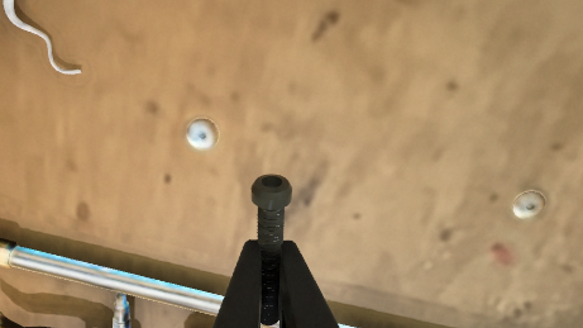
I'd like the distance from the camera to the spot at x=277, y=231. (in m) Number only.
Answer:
0.100
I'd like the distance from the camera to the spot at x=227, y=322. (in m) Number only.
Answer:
0.076
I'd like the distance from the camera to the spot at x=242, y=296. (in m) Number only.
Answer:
0.083
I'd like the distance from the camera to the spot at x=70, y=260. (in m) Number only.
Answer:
0.213
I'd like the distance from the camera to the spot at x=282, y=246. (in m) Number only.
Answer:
0.102
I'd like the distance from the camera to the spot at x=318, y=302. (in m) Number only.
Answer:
0.083
